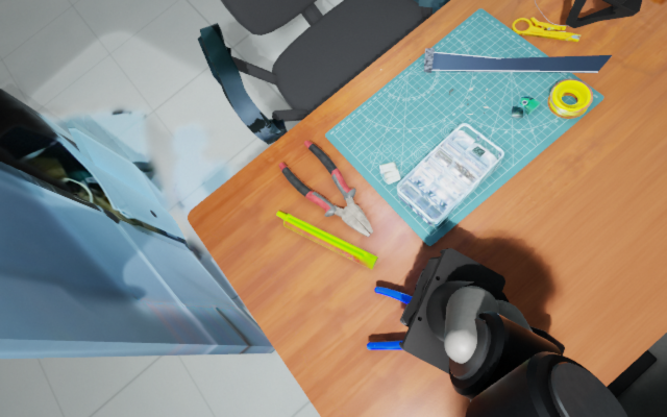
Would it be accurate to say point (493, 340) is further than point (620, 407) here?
Yes

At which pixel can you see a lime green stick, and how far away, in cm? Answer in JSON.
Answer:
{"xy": [299, 224], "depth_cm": 56.0}

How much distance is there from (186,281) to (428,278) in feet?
2.772

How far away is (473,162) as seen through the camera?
53.4 cm

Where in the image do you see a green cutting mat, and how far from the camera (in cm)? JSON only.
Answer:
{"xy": [369, 135], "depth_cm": 59.0}

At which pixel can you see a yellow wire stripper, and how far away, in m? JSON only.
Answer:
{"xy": [538, 27], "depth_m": 0.592}

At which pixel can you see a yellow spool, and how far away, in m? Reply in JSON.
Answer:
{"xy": [581, 90], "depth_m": 0.542}

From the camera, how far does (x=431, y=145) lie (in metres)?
0.567

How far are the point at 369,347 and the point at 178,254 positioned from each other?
936 mm

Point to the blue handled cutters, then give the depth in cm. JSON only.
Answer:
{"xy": [401, 295], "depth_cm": 48.1}

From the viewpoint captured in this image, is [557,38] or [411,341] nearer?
[411,341]

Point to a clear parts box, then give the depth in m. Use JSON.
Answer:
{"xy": [451, 163], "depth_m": 0.549}

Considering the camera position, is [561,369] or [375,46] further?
[375,46]

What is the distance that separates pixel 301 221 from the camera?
0.565 metres

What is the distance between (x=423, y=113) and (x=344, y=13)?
1.988ft

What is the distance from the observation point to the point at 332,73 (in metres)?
1.007

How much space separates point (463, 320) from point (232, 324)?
89.7cm

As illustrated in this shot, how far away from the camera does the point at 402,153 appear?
57.1cm

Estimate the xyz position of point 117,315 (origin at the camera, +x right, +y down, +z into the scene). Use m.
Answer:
(-0.333, 0.165, 0.644)

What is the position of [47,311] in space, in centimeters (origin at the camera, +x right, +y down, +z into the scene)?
(-35.3, 12.7, 51.5)

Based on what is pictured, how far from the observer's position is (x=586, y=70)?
55.7 cm

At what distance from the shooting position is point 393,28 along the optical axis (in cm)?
101.6

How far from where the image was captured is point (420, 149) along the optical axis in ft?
1.863
